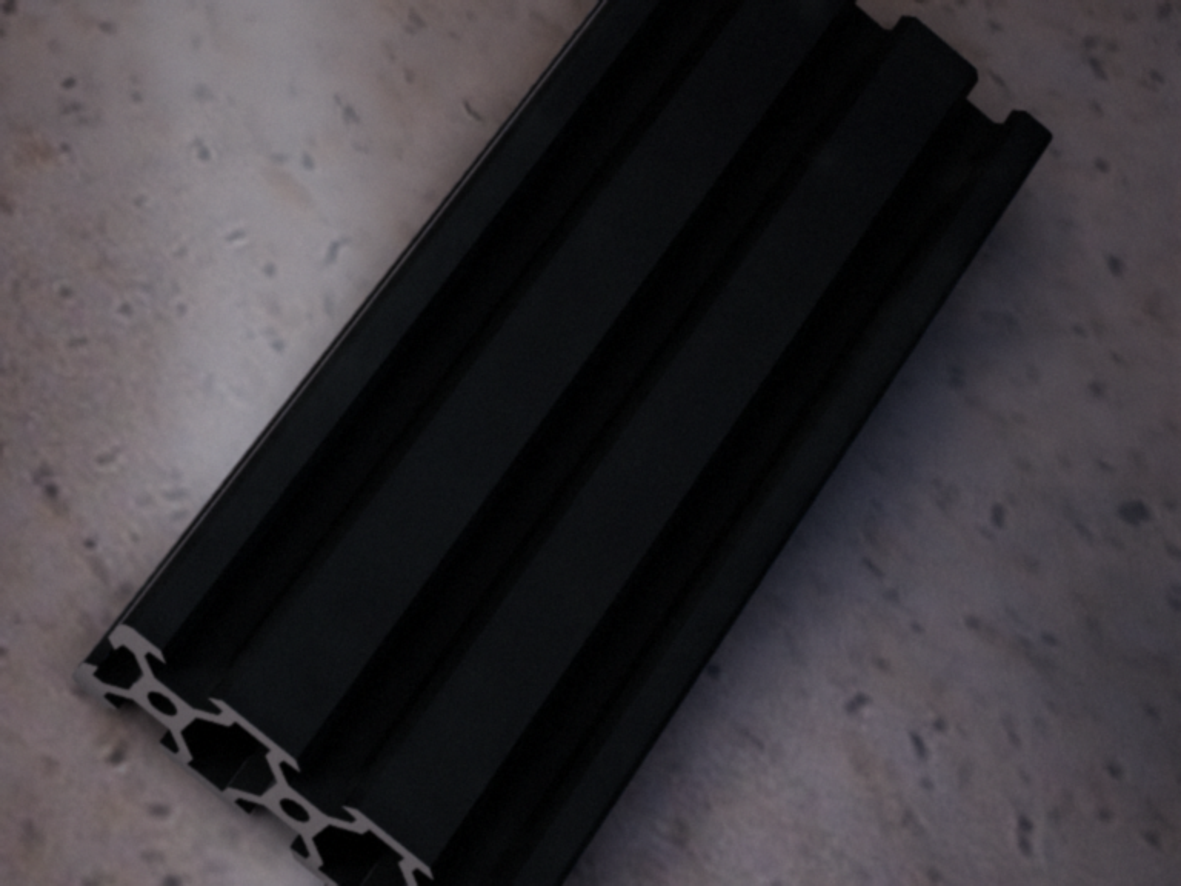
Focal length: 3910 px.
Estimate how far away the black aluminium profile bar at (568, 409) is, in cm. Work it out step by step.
Real size: about 6.0 cm
Edges: (388, 269), (770, 567)
Size in pixels = sqrt((770 - 388)^2 + (567 - 269)^2) = 484 px
Depth = focal length * real size / size in pixels = 3910 * 6.0 / 484 = 48.5 cm
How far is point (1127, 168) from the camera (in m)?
0.567
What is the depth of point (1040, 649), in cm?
52.8
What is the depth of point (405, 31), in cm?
52.1
